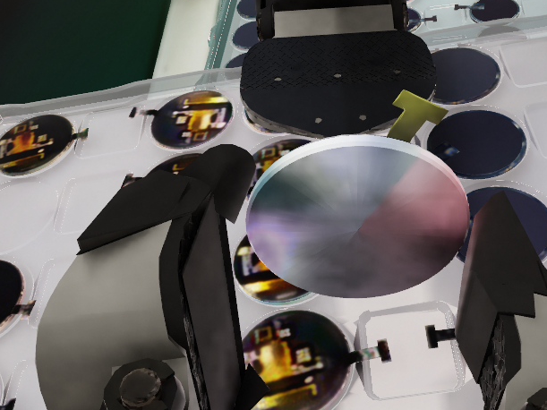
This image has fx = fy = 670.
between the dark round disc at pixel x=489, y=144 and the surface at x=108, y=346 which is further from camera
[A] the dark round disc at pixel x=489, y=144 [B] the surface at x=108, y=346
A
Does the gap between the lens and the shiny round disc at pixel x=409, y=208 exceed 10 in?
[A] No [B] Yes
A
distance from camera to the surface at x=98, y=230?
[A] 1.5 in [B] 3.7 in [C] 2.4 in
B
